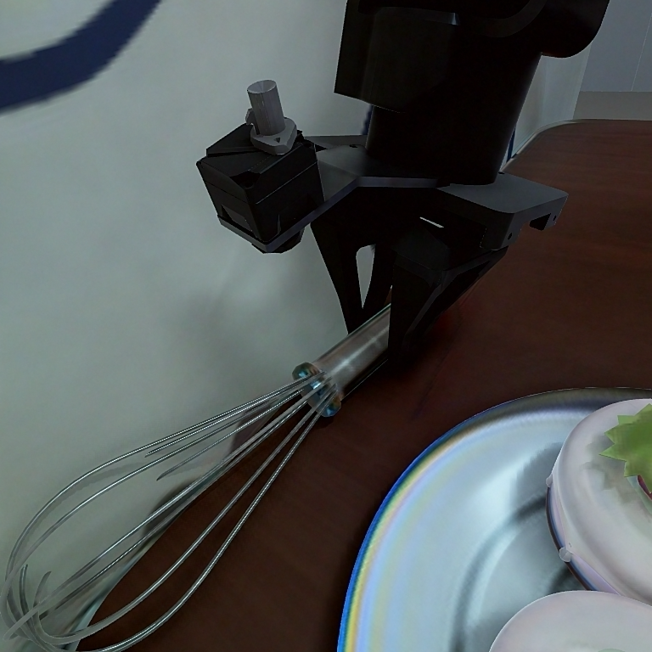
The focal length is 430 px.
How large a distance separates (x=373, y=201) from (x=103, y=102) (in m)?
0.10

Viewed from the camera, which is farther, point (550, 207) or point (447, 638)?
point (550, 207)

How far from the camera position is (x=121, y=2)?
13.5 cm

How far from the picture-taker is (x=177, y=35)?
0.15 m

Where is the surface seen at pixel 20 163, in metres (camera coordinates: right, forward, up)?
(-0.085, 0.118, 0.045)

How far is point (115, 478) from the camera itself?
16.6cm

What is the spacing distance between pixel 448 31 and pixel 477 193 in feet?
0.17

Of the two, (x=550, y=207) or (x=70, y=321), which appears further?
(x=550, y=207)

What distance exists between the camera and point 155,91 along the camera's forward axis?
0.490ft

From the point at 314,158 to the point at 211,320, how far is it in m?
0.09

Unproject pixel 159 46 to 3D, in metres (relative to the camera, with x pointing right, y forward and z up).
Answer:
(-0.058, 0.148, 0.097)

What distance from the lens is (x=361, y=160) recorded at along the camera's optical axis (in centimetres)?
15.5

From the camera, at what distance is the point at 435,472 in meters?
0.17

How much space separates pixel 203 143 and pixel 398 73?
0.08 metres

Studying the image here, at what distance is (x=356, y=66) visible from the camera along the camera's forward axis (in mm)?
161

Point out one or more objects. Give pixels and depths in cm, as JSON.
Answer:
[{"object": "whisk", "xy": [330, 366], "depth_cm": 20.9}]

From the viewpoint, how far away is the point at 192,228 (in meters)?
0.17
